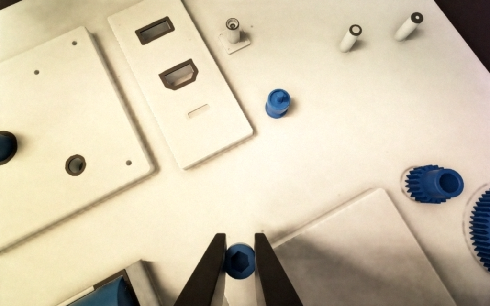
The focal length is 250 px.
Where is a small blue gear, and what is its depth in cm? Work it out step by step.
Pixel: (433, 181)
Endpoints: (434, 165), (434, 203)
Span in the image = 203 - 165 = 38 px
Actual span ≈ 2.2 cm
Depth = focal length * actual span / span in the image = 250 * 2.2 / 38 = 14.5 cm
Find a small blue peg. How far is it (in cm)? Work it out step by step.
Pixel: (274, 109)
Endpoints: (273, 118), (282, 89)
Span in the image = sqrt((282 - 273)^2 + (118 - 89)^2) = 30 px
Actual span ≈ 1.9 cm
Depth = focal length * actual span / span in the image = 250 * 1.9 / 30 = 15.8 cm
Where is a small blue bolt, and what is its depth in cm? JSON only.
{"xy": [236, 260], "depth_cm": 10.0}
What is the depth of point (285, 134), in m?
0.16
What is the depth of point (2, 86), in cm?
15.8
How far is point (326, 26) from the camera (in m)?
0.17
